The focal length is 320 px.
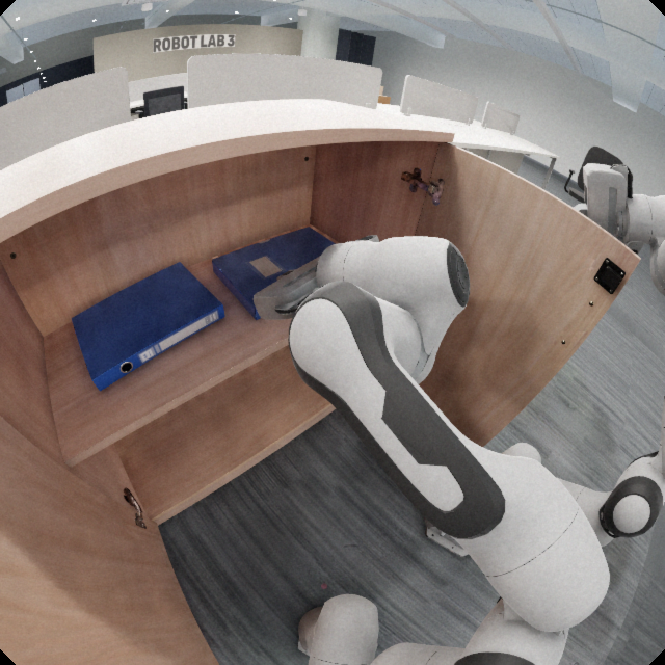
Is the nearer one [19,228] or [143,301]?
[19,228]

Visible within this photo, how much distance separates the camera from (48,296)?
1.709 ft

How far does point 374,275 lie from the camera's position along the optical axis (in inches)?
13.20

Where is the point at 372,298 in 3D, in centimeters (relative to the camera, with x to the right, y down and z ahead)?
(3.5, -2.9, 27.1)

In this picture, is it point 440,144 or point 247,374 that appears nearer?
point 440,144

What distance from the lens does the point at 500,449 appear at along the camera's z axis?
101.1 cm

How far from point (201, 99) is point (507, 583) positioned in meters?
1.590

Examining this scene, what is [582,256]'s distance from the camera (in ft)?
1.300

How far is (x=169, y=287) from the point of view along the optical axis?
662 millimetres

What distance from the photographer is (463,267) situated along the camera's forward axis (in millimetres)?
316

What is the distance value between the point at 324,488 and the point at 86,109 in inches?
61.50

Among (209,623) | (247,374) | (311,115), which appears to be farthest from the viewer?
(247,374)

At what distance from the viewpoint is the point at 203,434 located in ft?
2.872

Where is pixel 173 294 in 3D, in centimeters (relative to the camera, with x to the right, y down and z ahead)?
(-35.8, -8.5, 64.6)

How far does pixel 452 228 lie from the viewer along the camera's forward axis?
614mm

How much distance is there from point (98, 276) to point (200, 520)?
0.717 m

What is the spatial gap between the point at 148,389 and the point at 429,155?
739mm
